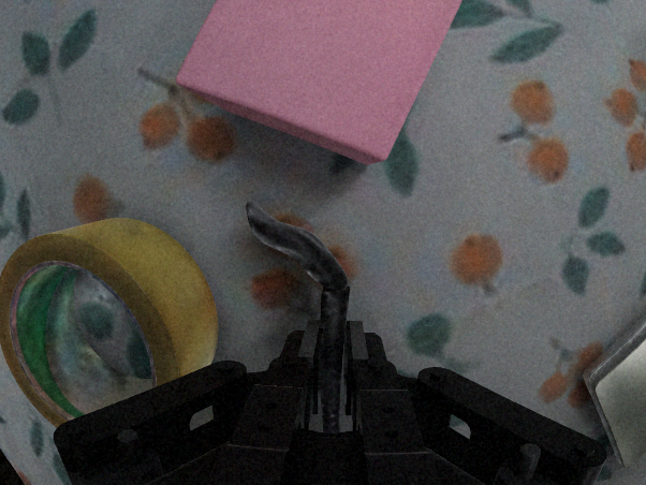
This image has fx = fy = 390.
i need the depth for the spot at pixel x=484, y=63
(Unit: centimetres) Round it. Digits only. 16
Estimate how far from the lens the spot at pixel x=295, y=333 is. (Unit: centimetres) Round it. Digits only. 15
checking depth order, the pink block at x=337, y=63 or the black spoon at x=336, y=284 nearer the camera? pink block
